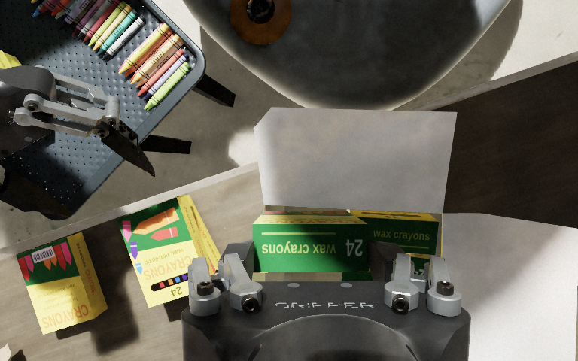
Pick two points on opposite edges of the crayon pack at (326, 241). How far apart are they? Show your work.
Physical span ≈ 6.6 cm
Opposite edges: (254, 241), (366, 241)
Apparent span = 366 - 254 = 112 px
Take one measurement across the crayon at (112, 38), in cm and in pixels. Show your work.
Physical span ≈ 8.0 cm
Opposite edges: (97, 56), (136, 11)
Apparent span = √((136 - 97)² + (56 - 11)²) = 60 px
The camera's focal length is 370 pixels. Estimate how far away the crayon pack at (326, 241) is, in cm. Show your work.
Depth = focal length · physical span / apparent span = 370 · 6.6 / 112 = 21.8 cm
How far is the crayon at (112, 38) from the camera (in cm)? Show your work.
Depth = focal length · physical span / apparent span = 370 · 8.0 / 60 = 49.3 cm
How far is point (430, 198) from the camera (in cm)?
28.1
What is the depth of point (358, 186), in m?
0.286
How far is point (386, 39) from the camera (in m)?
0.530
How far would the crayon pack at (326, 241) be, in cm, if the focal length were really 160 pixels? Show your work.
Depth = focal length · physical span / apparent span = 160 · 6.6 / 112 = 9.4 cm
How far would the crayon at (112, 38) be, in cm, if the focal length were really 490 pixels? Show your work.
Depth = focal length · physical span / apparent span = 490 · 8.0 / 60 = 65.3 cm
